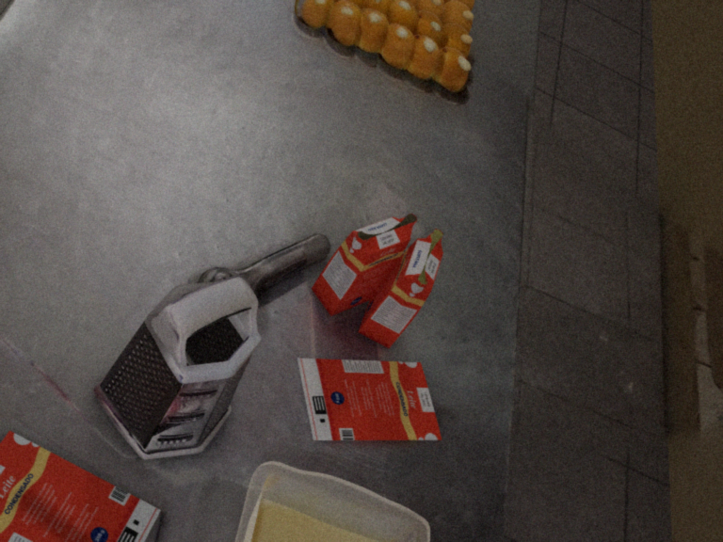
Estimate depth: the metal lime squeezer near 259,276.
A. 544 mm B. 255 mm C. 1164 mm
Answer:
C
The point at 227,39 or the flattened red carton near 345,399, which one's closer?
A. the flattened red carton near 345,399 B. the point at 227,39
Answer:
A
The point at 372,86: how much farther than the box grater near 183,420?
A. 533 mm B. 351 mm
Answer:
A
Which of the point at 249,16 and the point at 125,201 is at the front, depth-wise?
A. the point at 125,201 B. the point at 249,16
Answer:
A
